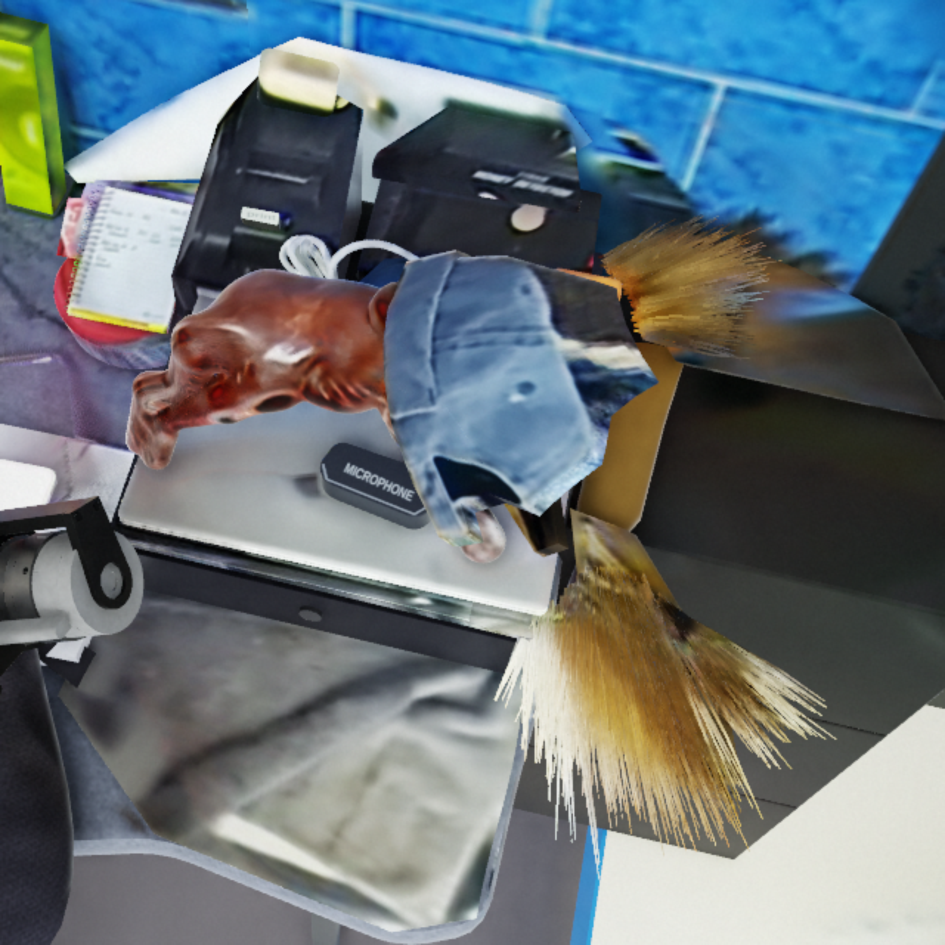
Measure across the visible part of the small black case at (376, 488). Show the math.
Real size ≈ 4.3 cm
Opposite edges: (367, 512), (389, 458)
Size in pixels = sqrt((389 - 367)^2 + (512 - 458)^2) = 58 px
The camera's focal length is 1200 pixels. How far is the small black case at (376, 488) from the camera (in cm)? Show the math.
Depth = focal length * real size / size in pixels = 1200 * 4.3 / 58 = 89.0 cm
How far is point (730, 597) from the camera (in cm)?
101.3
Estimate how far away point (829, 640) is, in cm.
104.2
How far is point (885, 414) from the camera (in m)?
1.064
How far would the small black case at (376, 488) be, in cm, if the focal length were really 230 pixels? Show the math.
Depth = focal length * real size / size in pixels = 230 * 4.3 / 58 = 17.1 cm
